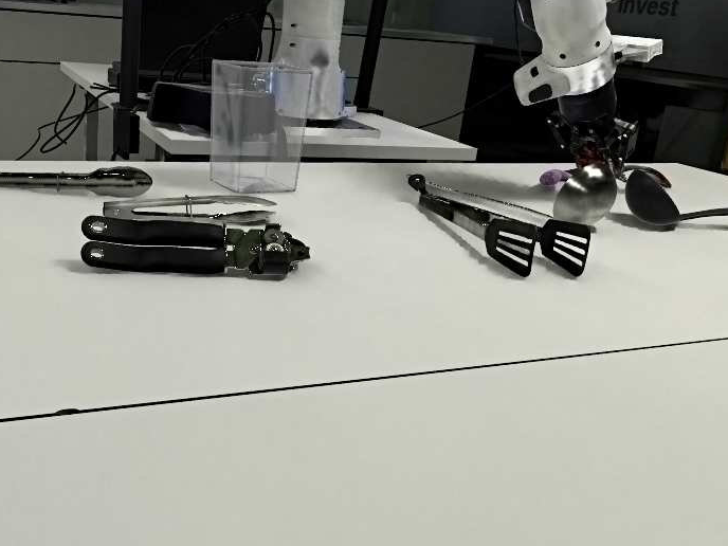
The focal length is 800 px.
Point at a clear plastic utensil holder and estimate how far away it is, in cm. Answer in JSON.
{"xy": [272, 143], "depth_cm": 105.1}
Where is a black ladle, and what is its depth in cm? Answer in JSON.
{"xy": [651, 205], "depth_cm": 105.4}
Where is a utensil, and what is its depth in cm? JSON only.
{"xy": [593, 180], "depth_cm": 98.7}
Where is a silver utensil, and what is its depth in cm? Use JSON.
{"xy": [124, 210], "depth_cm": 88.1}
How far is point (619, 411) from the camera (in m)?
0.55
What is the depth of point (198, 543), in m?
0.38
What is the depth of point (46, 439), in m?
0.45
